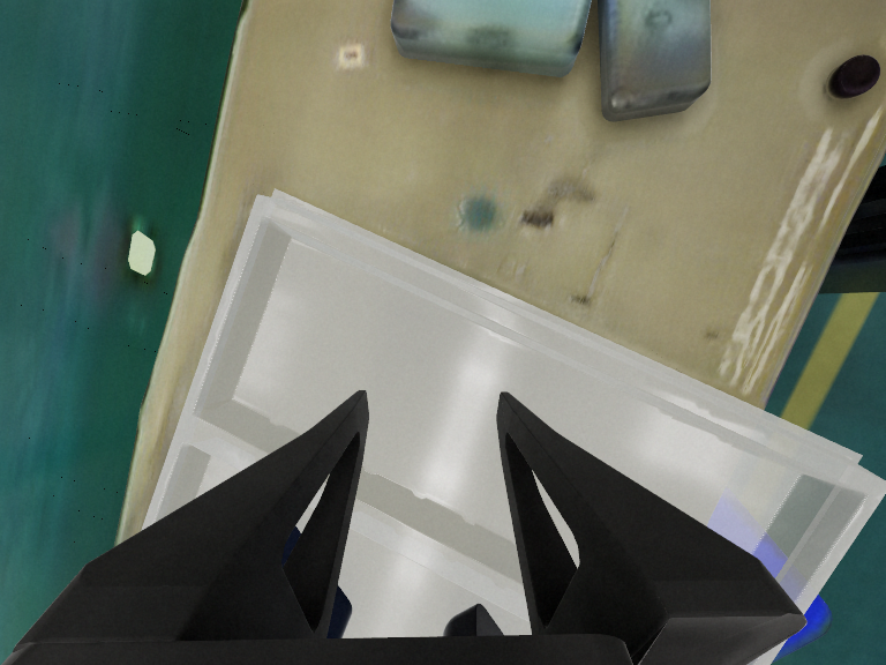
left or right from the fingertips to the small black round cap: right
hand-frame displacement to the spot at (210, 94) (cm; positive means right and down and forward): (-13.4, -11.5, 14.6)
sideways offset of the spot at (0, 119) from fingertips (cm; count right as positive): -28.7
